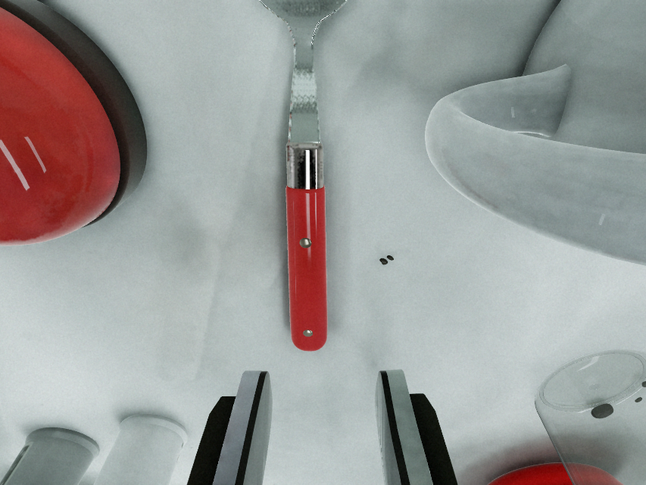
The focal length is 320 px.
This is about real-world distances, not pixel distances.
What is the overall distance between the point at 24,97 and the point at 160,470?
7.91 inches

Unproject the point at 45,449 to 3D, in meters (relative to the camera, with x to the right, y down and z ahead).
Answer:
(-0.172, 0.128, 0.201)

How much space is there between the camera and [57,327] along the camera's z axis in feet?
0.528

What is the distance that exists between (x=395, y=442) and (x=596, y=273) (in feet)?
0.428

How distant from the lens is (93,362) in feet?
0.577

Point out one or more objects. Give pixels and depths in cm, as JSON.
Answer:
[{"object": "red handled spoon", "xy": [309, 294], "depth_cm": 13.5}]

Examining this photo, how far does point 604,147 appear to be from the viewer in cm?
7.3

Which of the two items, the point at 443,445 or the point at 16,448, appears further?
the point at 16,448

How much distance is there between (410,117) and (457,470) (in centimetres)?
27.3

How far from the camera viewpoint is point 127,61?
9.8 cm

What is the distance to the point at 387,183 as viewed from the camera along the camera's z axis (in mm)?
120

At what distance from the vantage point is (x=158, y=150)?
0.371 feet

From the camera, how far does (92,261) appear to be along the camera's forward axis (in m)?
0.139

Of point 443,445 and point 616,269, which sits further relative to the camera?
point 616,269

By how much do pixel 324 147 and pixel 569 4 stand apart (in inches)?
3.04

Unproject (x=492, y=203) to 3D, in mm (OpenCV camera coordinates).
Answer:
(28, -7, 54)

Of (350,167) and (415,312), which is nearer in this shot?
(350,167)

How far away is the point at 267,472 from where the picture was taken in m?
0.250
